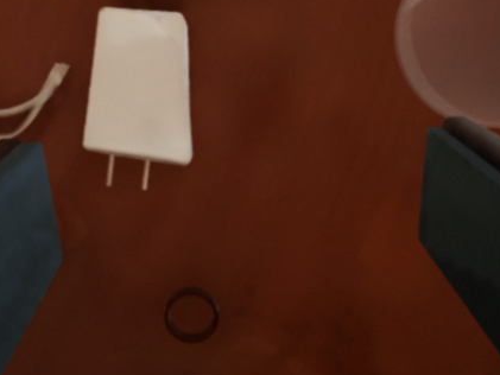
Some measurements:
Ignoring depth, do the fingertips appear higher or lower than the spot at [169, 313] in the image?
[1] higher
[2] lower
1
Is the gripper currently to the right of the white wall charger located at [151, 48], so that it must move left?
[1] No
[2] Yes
2
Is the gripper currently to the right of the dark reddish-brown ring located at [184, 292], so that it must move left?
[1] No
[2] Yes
2
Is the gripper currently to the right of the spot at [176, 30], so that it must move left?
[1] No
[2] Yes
2
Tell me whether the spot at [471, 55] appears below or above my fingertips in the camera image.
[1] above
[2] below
1
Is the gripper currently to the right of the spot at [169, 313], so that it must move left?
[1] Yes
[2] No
1
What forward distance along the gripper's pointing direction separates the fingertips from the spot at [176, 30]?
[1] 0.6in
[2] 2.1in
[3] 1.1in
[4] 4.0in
4
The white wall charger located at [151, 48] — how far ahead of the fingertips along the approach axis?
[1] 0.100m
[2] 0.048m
1
